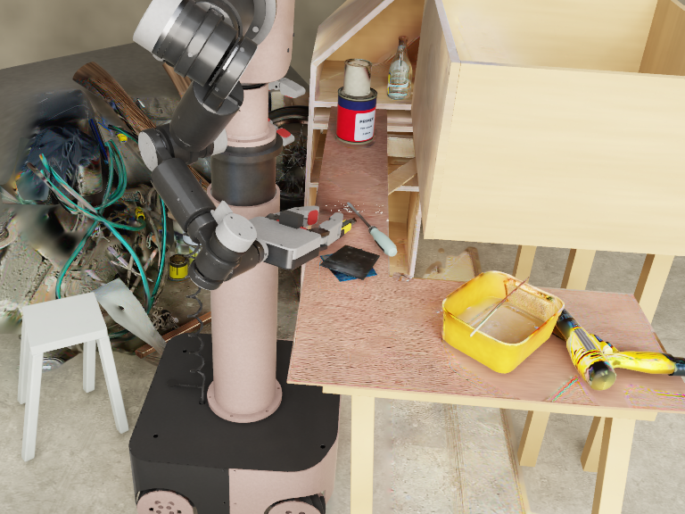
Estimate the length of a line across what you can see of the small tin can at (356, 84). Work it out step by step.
Actual size ≈ 7.7 cm
Edge pixels: (355, 96), (358, 66)
Apparent size = √((358 - 355)² + (96 - 66)²) = 30 px
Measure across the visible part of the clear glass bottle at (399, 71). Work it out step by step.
Actual size ≈ 18.8 cm
Edge pixels: (398, 99), (402, 35)
Apparent size = √((402 - 398)² + (99 - 35)²) = 64 px
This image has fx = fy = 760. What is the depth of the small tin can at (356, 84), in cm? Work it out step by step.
Depth = focal length × actual size / apparent size = 760 × 7.7 / 30 = 195.1 cm
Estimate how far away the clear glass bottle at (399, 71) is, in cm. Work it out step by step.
Depth = focal length × actual size / apparent size = 760 × 18.8 / 64 = 223.2 cm
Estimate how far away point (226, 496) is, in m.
1.801
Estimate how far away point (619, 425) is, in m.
1.308
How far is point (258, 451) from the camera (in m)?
1.804
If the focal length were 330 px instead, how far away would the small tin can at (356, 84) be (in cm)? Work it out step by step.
Depth = focal length × actual size / apparent size = 330 × 7.7 / 30 = 84.7 cm
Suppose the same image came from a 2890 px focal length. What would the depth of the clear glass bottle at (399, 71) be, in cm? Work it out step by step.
Depth = focal length × actual size / apparent size = 2890 × 18.8 / 64 = 848.9 cm
